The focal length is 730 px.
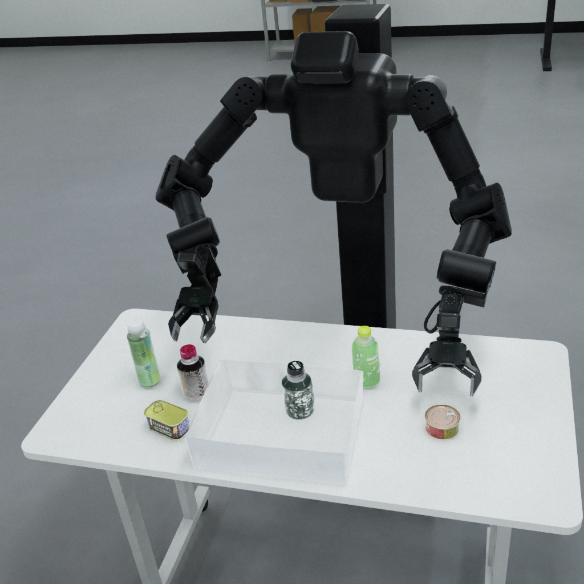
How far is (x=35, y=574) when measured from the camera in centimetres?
228.6

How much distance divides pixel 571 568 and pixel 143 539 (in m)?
1.248

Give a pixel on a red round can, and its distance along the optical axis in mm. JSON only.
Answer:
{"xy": [439, 425], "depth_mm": 1540}

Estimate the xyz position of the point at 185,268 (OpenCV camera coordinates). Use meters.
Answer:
(-0.248, -0.054, 1.684)

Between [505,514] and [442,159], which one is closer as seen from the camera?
[505,514]

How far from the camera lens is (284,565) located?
223.6cm

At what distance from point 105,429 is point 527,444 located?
0.932m

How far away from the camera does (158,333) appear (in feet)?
6.447

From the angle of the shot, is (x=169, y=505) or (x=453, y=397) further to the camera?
(x=169, y=505)

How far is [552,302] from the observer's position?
3287 mm

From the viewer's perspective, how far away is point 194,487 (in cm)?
253.5

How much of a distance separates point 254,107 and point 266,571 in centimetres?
137.9

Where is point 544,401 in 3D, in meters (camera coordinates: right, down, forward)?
(0.563, 0.244, 1.614)

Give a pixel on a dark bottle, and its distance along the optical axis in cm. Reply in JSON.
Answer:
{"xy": [303, 402], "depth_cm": 159.9}

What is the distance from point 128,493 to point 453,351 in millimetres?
914

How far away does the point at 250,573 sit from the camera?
7.291ft

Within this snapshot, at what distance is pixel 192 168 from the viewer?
6.548ft

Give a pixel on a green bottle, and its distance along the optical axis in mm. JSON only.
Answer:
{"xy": [362, 356], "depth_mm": 1649}

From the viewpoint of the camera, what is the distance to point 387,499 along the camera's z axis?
56.06 inches

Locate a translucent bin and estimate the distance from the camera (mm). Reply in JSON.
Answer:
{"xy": [262, 441], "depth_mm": 1583}
